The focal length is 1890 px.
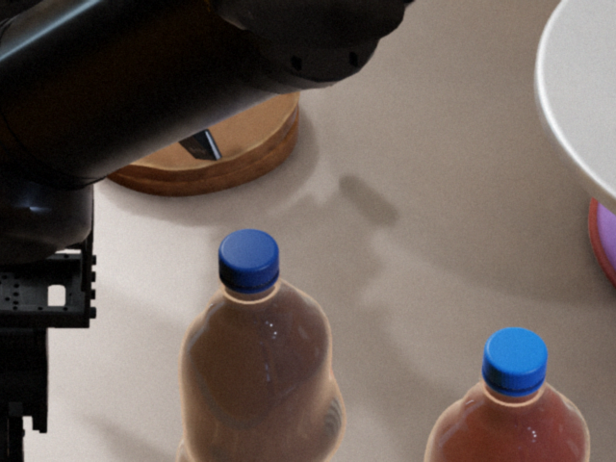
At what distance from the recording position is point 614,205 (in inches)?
42.80

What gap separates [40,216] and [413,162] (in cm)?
56.1

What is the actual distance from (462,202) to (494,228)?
31mm

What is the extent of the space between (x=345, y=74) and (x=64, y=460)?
0.507 m

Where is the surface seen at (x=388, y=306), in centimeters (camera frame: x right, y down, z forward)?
(5.1, 4.8, 120.5)

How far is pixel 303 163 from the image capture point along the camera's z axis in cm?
129.7

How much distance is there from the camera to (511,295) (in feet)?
3.976

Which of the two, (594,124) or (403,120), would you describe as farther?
(403,120)

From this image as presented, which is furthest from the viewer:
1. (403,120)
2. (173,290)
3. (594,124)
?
(403,120)

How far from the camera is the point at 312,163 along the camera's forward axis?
51.05 inches

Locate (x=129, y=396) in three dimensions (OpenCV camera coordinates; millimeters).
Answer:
(-109, 101, 1152)

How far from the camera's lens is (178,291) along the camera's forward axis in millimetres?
1213

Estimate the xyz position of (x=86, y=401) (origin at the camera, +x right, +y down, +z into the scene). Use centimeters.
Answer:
(-13.5, 10.4, 114.9)

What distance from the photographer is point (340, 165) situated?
1.296 meters

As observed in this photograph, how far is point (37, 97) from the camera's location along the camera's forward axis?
732 millimetres

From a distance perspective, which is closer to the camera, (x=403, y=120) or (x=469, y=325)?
(x=469, y=325)

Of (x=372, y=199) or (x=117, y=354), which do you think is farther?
(x=372, y=199)

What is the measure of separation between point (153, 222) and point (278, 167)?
3.87 inches

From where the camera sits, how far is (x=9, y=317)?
926mm

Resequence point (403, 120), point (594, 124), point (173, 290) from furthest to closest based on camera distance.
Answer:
point (403, 120) → point (173, 290) → point (594, 124)

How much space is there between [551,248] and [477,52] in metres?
0.201

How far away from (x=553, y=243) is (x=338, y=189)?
0.493 ft

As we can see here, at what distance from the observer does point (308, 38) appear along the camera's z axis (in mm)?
609
